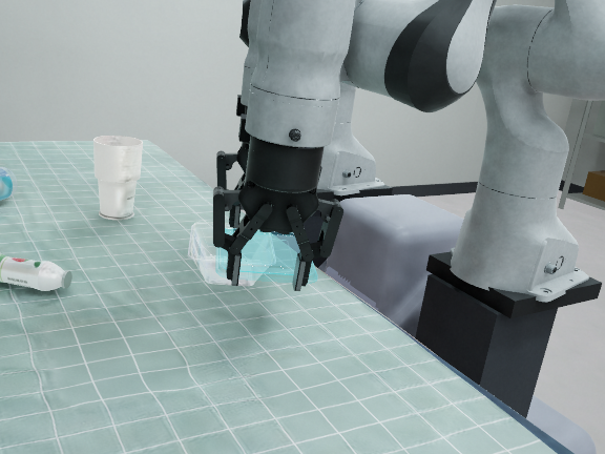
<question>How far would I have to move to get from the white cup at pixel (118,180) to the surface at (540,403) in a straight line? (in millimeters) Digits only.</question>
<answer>1017</answer>
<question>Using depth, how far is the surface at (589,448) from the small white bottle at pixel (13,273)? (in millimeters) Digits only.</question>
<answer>1149</answer>
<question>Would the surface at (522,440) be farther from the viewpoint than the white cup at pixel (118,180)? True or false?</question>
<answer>False.</answer>
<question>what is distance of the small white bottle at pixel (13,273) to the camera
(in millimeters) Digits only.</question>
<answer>767</answer>
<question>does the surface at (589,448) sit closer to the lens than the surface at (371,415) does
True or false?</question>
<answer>False.</answer>
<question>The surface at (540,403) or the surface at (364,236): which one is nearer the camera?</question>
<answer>surface at (364,236)</answer>
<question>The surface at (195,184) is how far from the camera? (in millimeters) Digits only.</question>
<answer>1305</answer>
